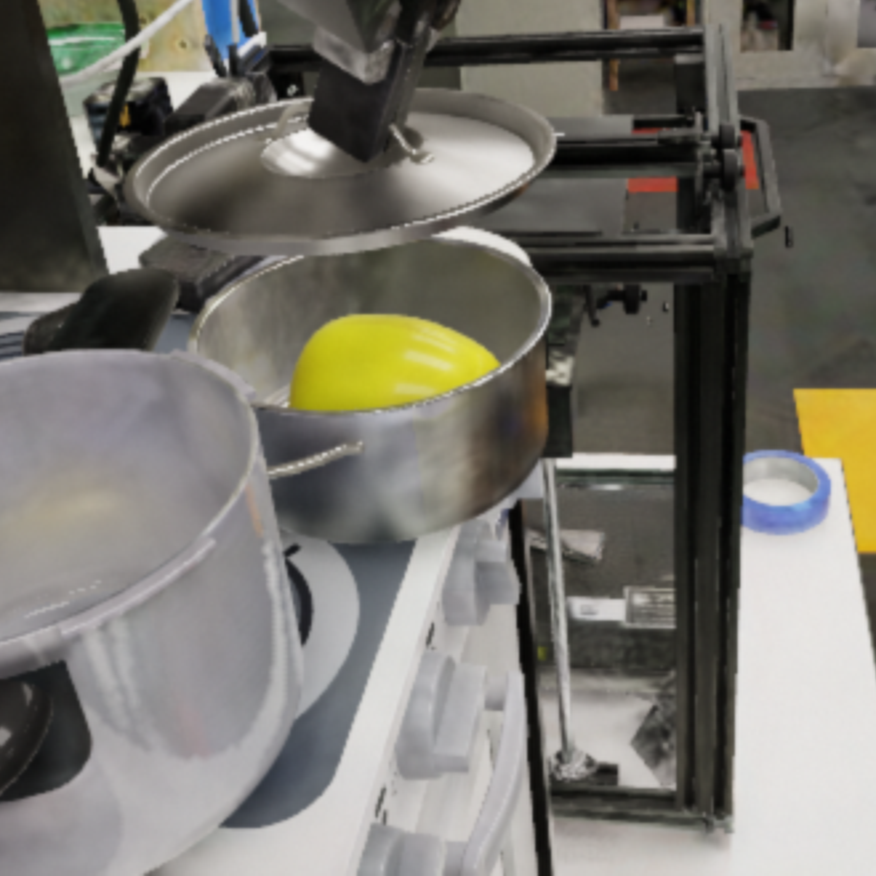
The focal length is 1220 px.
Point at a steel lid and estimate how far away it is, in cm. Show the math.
Pixel: (283, 206)
Endpoints: (122, 188), (550, 159)
Size in the image = √((550 - 122)² + (188 - 159)²) = 429 px
Actual size ≈ 11.6 cm
Distance from the camera = focal length · actual size / size in the image = 1220 · 11.6 / 429 = 33.0 cm
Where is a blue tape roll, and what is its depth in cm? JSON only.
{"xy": [752, 464], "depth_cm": 124.2}
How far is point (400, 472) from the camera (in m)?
0.370
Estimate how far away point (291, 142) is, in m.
0.354
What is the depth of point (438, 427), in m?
0.366
